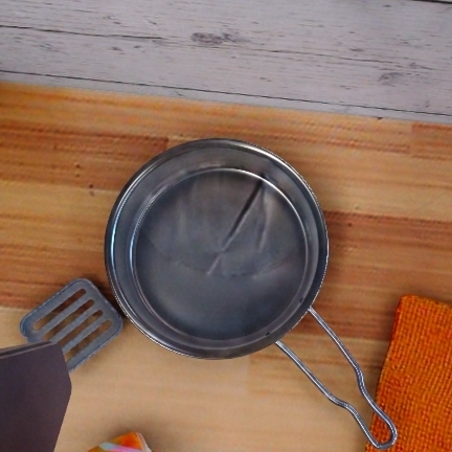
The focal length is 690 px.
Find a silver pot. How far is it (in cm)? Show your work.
Location: (194, 286)
Opposite edges: (238, 357), (315, 195)
Apparent size = sqrt((315 - 238)^2 + (357 - 195)^2) = 179 px
Actual size ≈ 7.9 cm
Distance from the camera = focal length * actual size / apparent size = 690 * 7.9 / 179 = 30.5 cm
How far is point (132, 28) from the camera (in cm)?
27.2
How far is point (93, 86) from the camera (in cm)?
34.3
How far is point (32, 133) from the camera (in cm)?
34.3
